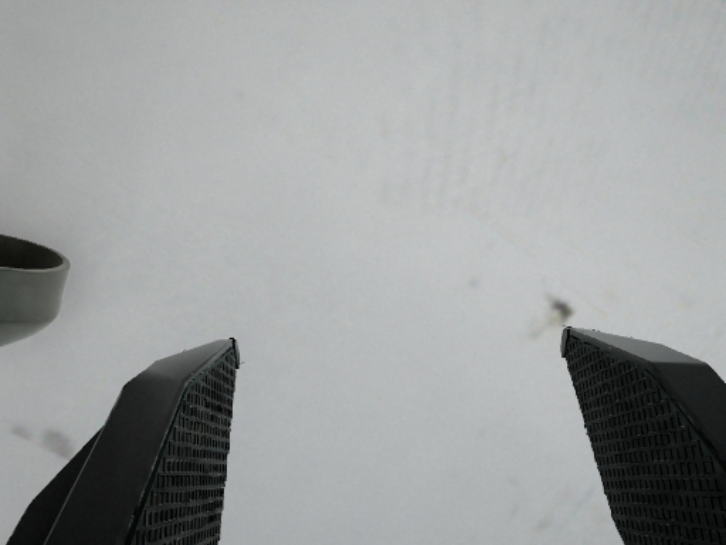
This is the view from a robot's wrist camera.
Give me the range from the camera to the spot at pixel [129, 542]. Use cm. Answer: around 5.4 centimeters
Say the depth of the spot at pixel [176, 376]. Use cm. Answer: around 7.6 centimeters
Tell me how far into the scene the spot at pixel [635, 524] sits, measured from the camera. Use cm. Answer: around 8.0 centimeters
checking depth order, the spot at pixel [159, 503] or the spot at pixel [620, 429] nearer the camera? Answer: the spot at pixel [159, 503]
